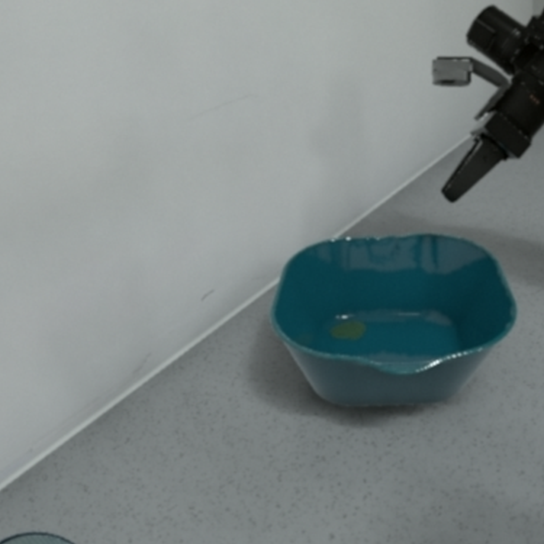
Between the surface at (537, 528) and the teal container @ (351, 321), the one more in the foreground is the surface at (537, 528).
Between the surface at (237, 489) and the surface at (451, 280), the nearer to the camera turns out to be the surface at (237, 489).
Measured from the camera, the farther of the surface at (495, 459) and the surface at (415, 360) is the surface at (415, 360).
